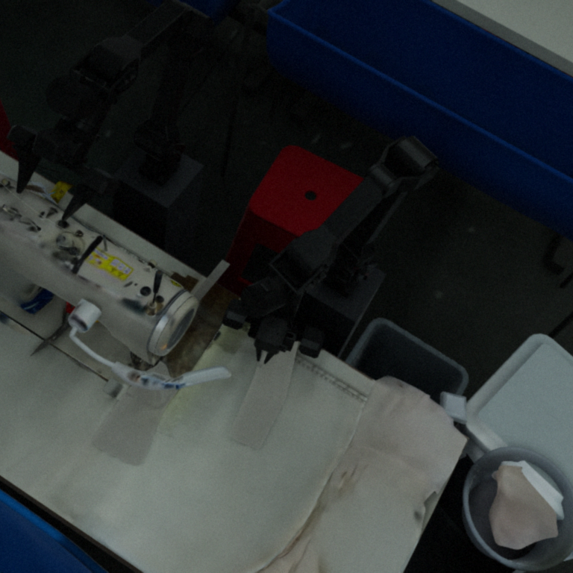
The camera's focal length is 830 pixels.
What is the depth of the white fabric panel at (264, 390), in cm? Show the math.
Actual size ≈ 7.2 cm
Edge pixels: (250, 384), (285, 399)
Size in pixels = √((285 - 250)² + (399 - 384)²) = 38 px
Depth = focal length · actual size / size in pixels = 830 · 7.2 / 38 = 157.3 cm
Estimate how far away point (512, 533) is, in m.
1.622
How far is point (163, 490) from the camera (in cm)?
145.4
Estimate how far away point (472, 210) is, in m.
2.858
